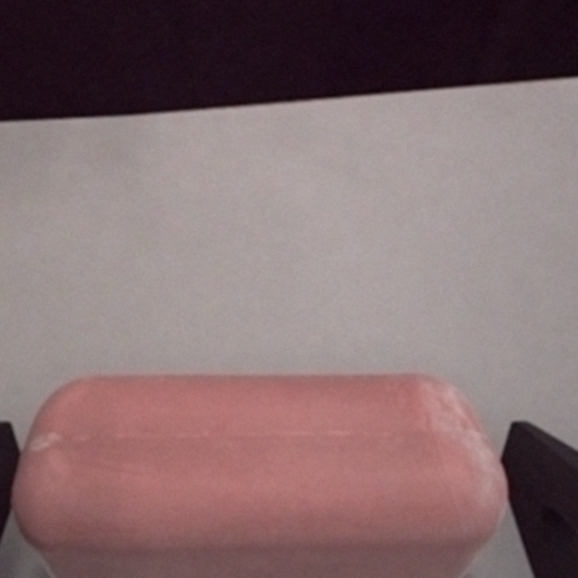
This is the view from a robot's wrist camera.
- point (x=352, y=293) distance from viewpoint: 0.176 metres
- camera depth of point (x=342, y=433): 0.076 metres
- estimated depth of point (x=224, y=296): 0.173 metres
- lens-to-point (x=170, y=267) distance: 0.182 metres
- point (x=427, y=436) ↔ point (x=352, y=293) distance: 0.103 metres
